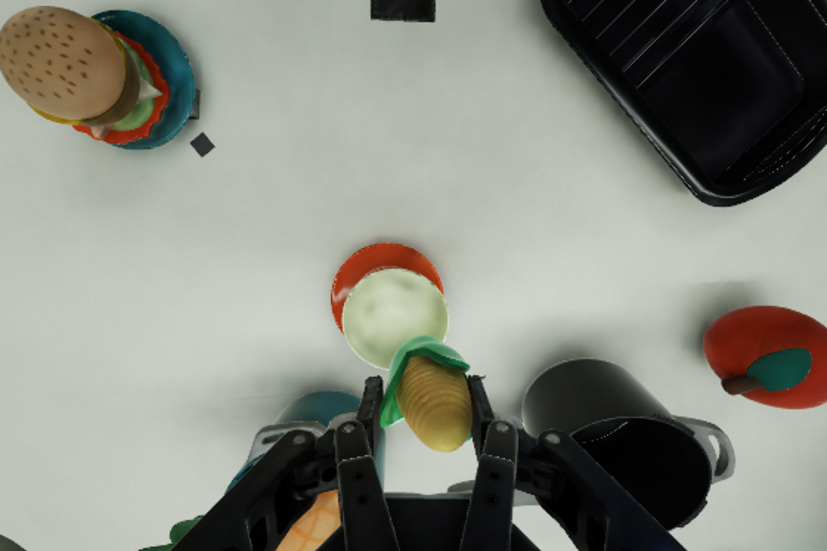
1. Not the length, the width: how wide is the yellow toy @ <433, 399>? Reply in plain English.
Just about 44 mm.
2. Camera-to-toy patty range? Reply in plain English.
It's about 223 mm away.
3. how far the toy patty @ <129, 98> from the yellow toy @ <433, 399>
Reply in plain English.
It's about 280 mm.
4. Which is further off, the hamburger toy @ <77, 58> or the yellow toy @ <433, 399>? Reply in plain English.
I think the hamburger toy.
